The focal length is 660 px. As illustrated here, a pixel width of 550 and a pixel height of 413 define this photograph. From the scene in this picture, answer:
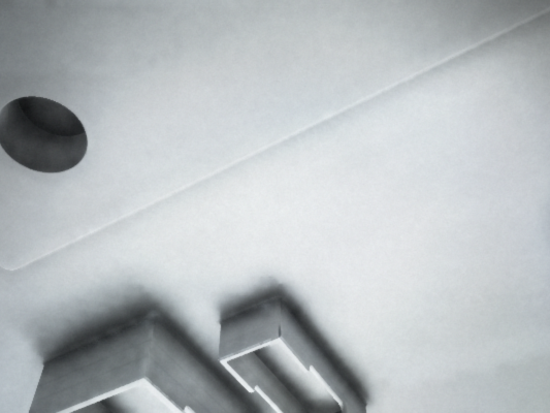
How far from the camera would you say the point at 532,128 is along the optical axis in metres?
0.14

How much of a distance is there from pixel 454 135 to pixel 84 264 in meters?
0.10

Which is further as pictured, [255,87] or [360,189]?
[360,189]

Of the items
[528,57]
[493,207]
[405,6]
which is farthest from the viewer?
[493,207]

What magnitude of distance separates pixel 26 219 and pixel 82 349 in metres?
0.06

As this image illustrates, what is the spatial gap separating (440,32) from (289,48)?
0.03 meters

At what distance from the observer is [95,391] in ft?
0.55

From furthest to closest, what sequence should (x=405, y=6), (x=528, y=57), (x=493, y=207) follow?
(x=493, y=207) > (x=528, y=57) > (x=405, y=6)

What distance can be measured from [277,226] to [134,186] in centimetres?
3.9

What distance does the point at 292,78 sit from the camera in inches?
4.70

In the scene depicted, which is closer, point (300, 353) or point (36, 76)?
point (36, 76)

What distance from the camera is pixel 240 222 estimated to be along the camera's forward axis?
15.8 centimetres

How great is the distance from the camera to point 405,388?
198mm

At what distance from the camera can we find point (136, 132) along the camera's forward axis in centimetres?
12.6

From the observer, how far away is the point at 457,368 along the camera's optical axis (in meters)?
0.19

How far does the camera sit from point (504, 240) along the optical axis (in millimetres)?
162

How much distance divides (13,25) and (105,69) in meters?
0.02

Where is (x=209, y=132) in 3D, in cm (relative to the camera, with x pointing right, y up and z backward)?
(-1.2, 1.4, -12.6)

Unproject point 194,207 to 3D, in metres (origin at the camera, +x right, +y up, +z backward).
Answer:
(-0.019, 0.000, -0.155)

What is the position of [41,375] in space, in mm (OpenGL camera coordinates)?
(-65, -47, -185)

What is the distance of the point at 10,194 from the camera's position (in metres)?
0.14

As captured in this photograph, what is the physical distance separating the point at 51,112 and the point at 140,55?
3.3 cm

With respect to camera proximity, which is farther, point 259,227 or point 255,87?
point 259,227
